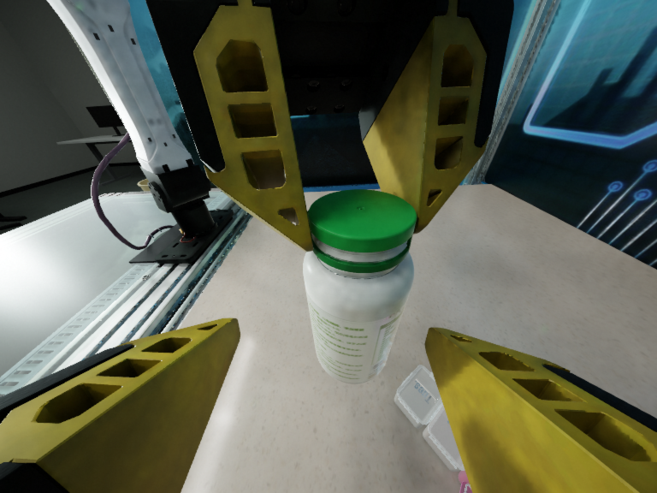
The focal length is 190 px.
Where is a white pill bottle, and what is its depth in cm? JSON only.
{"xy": [359, 236], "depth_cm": 5.7}
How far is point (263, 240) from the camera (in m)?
0.41
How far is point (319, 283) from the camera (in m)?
0.07
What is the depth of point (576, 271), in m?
0.29
